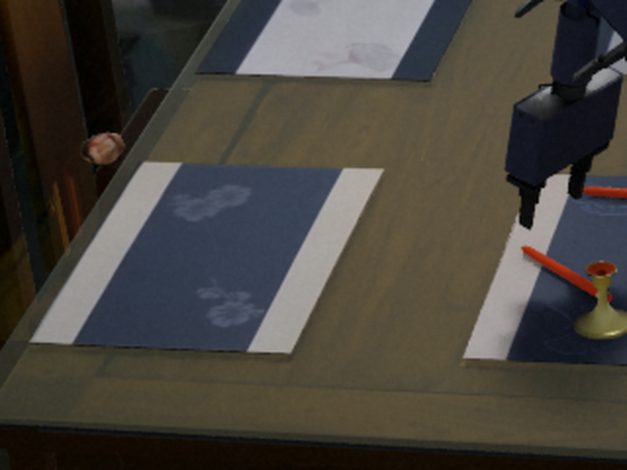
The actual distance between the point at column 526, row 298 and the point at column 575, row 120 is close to 0.23 meters.
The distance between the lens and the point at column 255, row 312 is 4.51 meters.
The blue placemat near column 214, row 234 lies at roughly 4.69 meters from the camera.
